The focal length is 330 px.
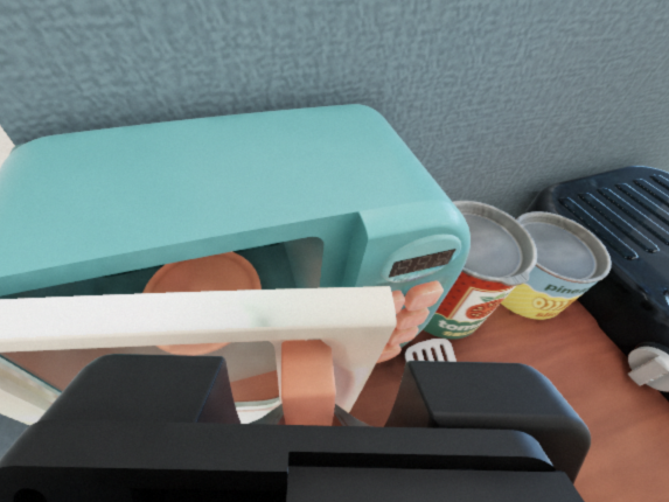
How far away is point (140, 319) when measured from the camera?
0.315ft

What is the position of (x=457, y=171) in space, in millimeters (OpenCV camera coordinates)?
(102, -70, 285)

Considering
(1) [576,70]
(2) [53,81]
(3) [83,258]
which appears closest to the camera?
(3) [83,258]

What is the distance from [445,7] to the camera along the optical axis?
0.172 meters

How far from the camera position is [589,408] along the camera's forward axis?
249 mm

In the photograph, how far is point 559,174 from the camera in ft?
1.118

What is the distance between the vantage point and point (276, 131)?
159 millimetres

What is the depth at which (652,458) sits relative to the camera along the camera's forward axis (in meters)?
0.235

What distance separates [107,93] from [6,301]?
0.109m

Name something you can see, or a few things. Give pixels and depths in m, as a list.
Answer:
- spatula [448,348]: 0.247 m

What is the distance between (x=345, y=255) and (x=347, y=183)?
0.106 feet

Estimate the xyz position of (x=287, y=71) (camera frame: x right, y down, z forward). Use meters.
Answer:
(-0.026, -0.099, 0.171)

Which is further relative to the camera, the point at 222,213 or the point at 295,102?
the point at 295,102

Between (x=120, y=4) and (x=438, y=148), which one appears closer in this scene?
(x=120, y=4)

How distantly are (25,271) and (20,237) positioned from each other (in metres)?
0.017

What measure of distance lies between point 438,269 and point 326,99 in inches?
4.58

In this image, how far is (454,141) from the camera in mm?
256

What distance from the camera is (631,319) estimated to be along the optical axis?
262 mm
